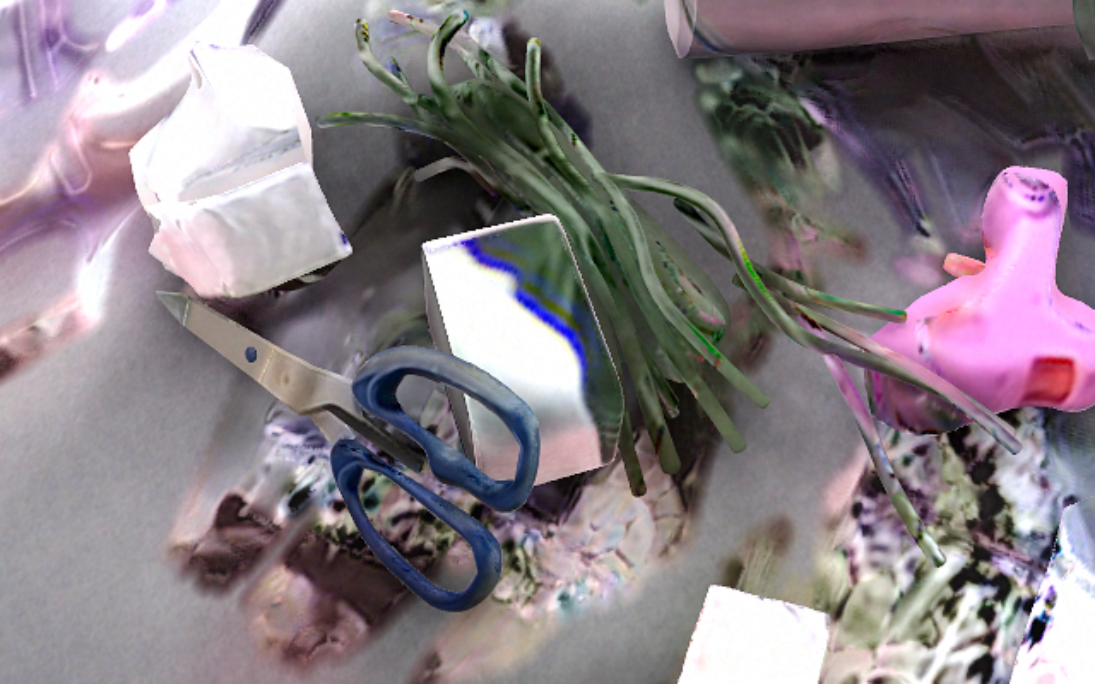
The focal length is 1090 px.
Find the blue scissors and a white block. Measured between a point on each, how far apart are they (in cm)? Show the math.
Blue scissors: at (319, 389), depth ≈ 38.2 cm
White block: at (233, 245), depth ≈ 38.3 cm
Difference in the image plane ≈ 5.9 cm
Depth difference = 38.3 - 38.2 = 0.1 cm
Straight-line distance = √(difference in the image plane² + depth difference²) = √(5.9² + 0.1²) = 5.9 cm
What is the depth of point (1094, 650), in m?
0.341
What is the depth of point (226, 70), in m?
0.416
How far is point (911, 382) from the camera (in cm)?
39.2
